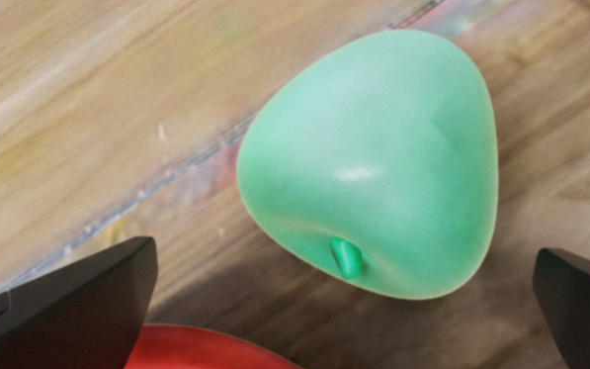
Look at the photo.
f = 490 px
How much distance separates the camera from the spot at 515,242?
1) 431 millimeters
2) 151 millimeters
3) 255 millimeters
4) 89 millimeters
2)
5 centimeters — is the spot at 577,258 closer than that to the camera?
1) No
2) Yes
1)
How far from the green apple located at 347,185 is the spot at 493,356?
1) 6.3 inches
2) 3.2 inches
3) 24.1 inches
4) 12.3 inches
2)
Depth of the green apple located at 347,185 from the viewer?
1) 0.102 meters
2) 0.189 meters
1)
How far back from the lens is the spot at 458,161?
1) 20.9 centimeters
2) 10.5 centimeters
2)
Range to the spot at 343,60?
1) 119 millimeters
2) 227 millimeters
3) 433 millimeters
1)
